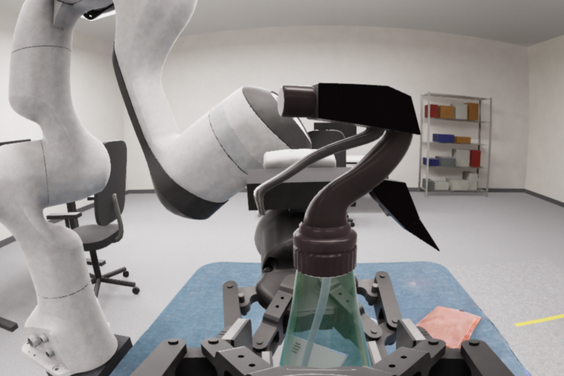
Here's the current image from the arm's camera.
1. What left/right and up/down correction puts the point at <154, 52> dead ahead of the jaws, in mm? Reply in plain English.
205 mm left and 262 mm up in the end effector's frame.
2. Closer to the jaws, the point at <380, 290> or is it the point at <269, 348>? Answer in a sentence.
I'd say the point at <269, 348>.
3. Along the approach direction, how far must the gripper still advance to reach the point at <154, 52>, in mm? Tell me briefly.
132 mm in the pointing direction.
